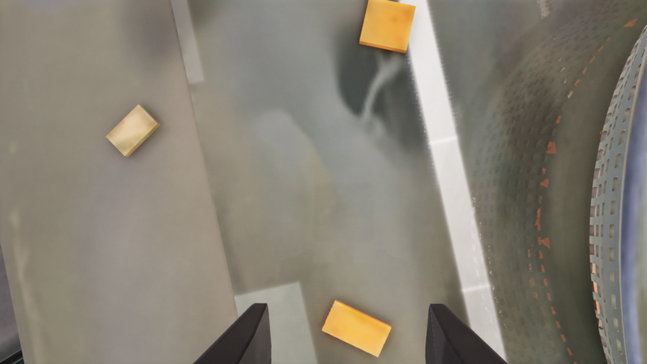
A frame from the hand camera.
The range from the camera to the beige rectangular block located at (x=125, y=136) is 197 millimeters.
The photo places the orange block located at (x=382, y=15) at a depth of 192 millimeters.
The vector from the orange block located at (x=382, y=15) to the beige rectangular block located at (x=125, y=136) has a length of 100 millimeters.
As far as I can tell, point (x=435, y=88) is 193 millimeters from the camera.
